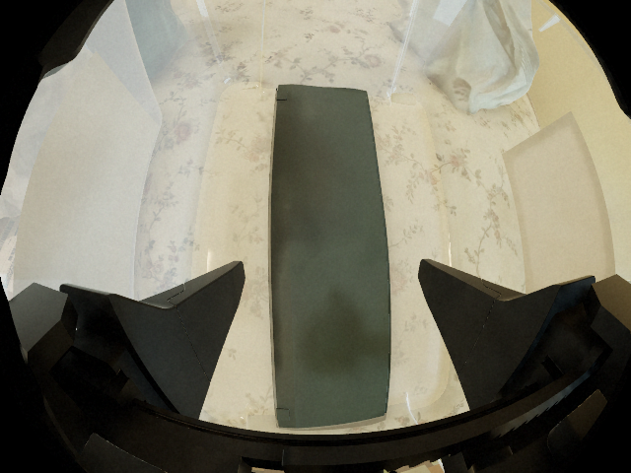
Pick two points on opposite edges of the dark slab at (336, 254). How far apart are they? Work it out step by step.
Real size ~ 12.8 cm
Edges: (268, 257), (388, 252)
Apparent size = sqrt((388 - 268)**2 + (257 - 252)**2) = 120 px
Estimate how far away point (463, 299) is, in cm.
7.1
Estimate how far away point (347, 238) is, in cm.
24.4
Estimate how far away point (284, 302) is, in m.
0.224
